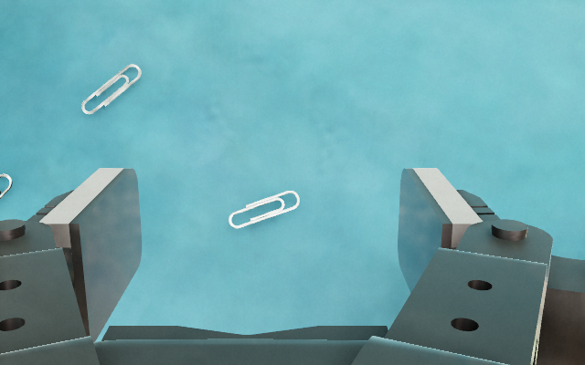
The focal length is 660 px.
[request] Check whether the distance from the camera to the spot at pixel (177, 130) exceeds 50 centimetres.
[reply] no
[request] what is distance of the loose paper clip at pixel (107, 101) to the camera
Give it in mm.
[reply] 258
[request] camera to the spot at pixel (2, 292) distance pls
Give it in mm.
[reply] 66
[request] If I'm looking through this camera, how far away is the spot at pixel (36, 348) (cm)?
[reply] 5.1
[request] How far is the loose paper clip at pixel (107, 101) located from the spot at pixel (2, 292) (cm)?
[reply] 20.2
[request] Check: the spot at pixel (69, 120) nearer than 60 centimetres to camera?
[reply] yes
